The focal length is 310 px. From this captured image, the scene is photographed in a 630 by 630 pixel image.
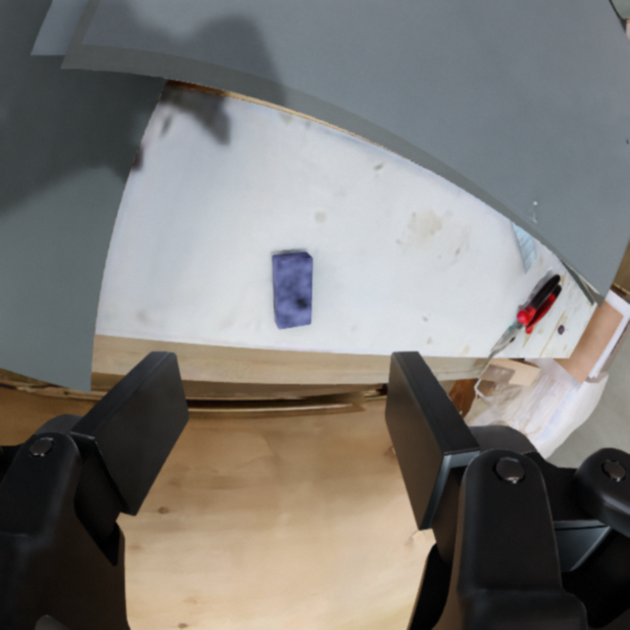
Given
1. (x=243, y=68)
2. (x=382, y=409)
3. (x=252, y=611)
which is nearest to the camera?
(x=243, y=68)

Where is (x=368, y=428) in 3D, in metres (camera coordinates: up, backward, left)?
(-0.526, -1.372, -0.248)

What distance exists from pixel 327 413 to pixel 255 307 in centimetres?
116.2

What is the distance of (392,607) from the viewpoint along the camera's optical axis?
88.6 centimetres

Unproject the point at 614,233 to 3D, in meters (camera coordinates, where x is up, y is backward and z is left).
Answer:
(0.105, -0.263, -0.387)

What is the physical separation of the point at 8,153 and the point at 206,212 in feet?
0.51

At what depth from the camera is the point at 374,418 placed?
1420 mm

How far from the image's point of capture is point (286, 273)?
0.784ft

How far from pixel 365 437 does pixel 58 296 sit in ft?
4.47

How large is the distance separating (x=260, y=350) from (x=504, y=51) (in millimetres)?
342

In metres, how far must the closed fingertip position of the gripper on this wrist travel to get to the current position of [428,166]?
0.13

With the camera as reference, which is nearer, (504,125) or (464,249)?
(504,125)

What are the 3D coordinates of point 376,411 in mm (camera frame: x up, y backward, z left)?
(-469, -1449, -298)

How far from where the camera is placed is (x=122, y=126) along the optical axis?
0.453 feet

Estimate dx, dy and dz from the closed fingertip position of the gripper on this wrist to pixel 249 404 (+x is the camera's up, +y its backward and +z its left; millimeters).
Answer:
(-320, -1060, 240)

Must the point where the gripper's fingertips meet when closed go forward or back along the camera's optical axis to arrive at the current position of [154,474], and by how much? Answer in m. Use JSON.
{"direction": "back", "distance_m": 0.025}

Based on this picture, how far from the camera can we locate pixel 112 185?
0.502 feet

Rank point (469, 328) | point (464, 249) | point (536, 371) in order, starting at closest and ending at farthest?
point (464, 249), point (469, 328), point (536, 371)

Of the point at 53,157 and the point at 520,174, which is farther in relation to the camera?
the point at 520,174

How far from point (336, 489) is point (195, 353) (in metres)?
1.08

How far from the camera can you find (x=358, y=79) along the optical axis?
111 millimetres

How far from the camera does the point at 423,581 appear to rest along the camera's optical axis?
36mm

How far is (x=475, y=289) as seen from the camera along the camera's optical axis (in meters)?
0.35

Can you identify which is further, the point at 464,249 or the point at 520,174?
the point at 464,249

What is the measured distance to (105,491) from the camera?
0.04 m

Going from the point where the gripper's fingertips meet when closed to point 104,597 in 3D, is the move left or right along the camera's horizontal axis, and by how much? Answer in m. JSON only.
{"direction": "left", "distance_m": 0.022}

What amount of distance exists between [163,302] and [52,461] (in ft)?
0.71
